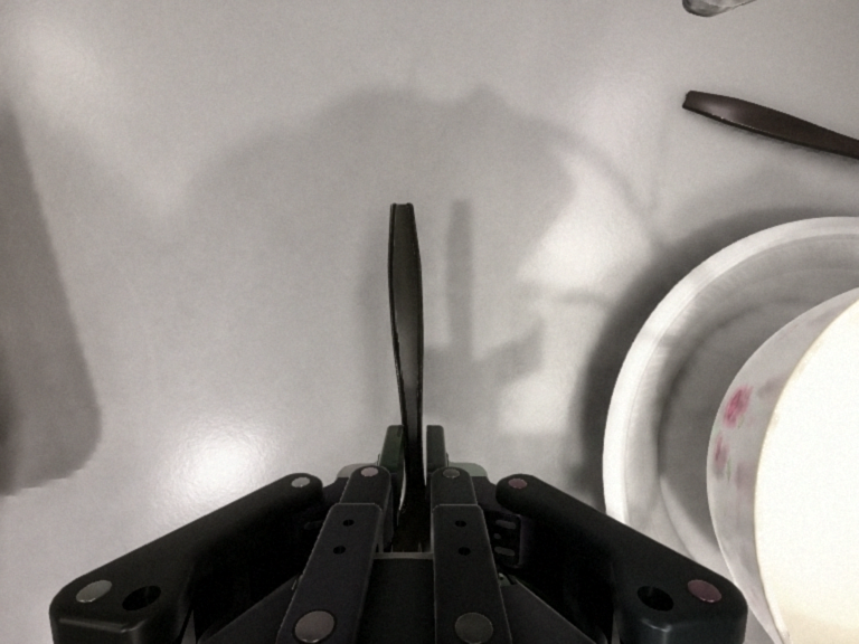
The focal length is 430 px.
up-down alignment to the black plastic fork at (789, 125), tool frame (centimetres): up 14.2
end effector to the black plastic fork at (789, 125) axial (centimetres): 6.6
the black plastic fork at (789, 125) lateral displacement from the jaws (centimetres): right 18.6
